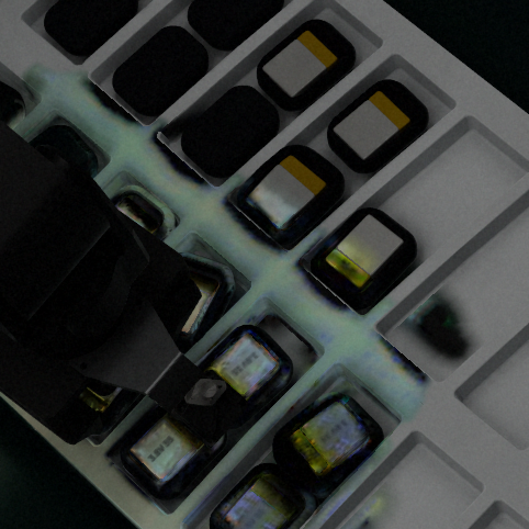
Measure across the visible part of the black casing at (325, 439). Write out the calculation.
True size ≈ 4.9 cm
Endpoints: (290, 475), (360, 406)
Size in pixels = √((360 - 290)² + (475 - 406)²) = 98 px
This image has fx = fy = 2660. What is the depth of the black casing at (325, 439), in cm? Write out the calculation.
Distance from the camera = focal length · true size / size in pixels = 2660 · 4.9 / 98 = 133.0 cm
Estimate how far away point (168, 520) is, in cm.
131.2
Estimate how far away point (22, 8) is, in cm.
146.2
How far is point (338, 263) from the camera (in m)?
1.343
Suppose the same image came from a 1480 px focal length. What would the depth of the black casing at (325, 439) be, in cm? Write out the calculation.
Distance from the camera = focal length · true size / size in pixels = 1480 · 4.9 / 98 = 74.0 cm
